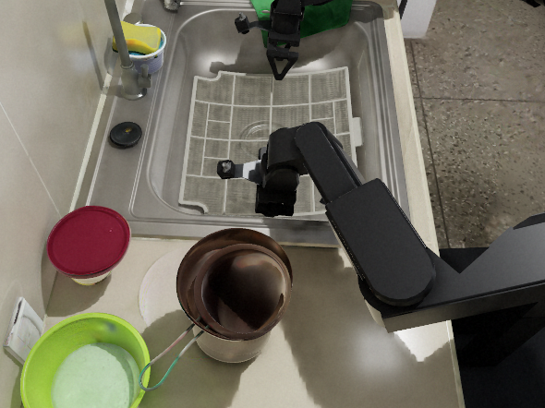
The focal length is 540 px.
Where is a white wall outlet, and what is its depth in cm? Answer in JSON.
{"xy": [20, 332], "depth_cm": 71.0}
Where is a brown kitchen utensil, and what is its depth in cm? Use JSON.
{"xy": [240, 303], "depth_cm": 77.1}
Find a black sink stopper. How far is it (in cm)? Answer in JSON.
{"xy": [118, 132], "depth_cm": 99.0}
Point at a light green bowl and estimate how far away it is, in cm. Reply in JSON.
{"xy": [85, 399], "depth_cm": 73.2}
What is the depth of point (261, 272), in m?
0.741
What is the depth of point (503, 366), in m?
1.485
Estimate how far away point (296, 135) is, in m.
0.810
